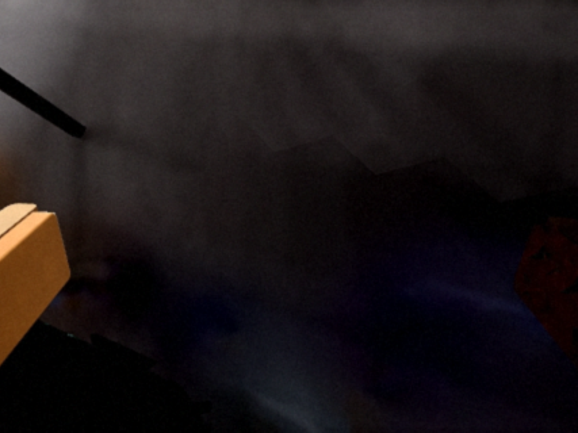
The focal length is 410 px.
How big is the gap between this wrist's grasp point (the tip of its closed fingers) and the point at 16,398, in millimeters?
902

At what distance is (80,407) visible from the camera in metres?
0.700

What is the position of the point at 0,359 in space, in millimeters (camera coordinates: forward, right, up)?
(50, -36, -18)

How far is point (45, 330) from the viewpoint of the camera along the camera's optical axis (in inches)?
30.33

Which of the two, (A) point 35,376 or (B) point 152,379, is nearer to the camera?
(B) point 152,379

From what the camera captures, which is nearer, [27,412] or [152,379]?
[152,379]

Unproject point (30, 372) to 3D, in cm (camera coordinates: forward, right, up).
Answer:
(75.1, -47.9, -28.9)

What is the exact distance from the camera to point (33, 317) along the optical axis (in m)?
0.057

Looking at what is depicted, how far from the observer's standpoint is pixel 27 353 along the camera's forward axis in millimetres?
766

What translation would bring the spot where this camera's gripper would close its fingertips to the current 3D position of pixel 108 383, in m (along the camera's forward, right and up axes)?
(0.633, -0.309, -0.281)

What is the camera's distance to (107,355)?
71.7 centimetres

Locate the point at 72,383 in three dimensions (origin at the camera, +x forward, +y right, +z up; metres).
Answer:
(0.719, -0.384, -0.295)

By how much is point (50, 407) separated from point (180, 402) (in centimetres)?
25.9

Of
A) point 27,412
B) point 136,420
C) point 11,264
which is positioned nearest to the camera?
point 11,264

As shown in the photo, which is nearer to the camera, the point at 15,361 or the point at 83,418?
the point at 83,418

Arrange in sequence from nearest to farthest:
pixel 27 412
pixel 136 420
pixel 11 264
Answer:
pixel 11 264 < pixel 136 420 < pixel 27 412

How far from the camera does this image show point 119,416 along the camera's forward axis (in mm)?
675

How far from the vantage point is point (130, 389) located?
685 mm

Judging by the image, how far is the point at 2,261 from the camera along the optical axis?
50mm

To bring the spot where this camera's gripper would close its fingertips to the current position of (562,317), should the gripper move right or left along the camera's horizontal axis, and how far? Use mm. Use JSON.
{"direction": "right", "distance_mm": 37}

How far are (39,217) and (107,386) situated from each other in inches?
29.66

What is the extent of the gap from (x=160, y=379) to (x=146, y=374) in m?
0.028

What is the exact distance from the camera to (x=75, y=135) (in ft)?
4.093

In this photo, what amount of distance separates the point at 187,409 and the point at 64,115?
3.100ft

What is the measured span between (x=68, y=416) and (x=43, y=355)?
0.126m
